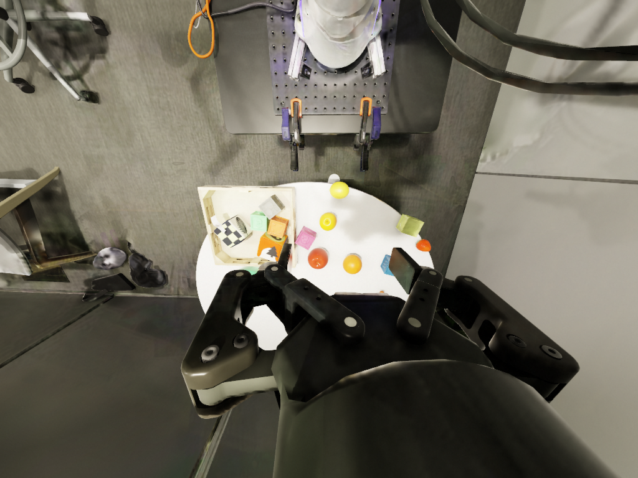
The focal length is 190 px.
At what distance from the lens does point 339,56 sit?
16.05 inches

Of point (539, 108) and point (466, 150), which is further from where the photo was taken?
point (466, 150)

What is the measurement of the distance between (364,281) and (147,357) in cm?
149.3

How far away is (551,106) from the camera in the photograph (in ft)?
2.694

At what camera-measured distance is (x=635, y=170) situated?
0.592 m

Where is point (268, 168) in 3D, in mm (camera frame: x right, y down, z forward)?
(-355, -494, 1313)

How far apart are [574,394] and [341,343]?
132.1 centimetres

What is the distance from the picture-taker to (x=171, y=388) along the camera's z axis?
1041mm

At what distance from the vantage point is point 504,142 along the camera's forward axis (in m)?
1.035

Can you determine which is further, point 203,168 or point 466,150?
point 203,168

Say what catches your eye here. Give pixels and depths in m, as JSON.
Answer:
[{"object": "yellow green block", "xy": [412, 224], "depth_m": 0.602}, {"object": "swivel chair", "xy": [20, 23], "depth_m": 0.847}]

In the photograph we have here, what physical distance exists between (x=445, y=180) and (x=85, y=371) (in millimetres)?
2579

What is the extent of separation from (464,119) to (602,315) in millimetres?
1115

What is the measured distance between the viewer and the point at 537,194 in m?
0.872

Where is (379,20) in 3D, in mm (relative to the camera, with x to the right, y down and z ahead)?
(129, -464, 399)

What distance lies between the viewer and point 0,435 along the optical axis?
0.870m

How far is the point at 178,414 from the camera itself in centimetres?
93.0

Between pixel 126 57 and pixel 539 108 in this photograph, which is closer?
pixel 539 108
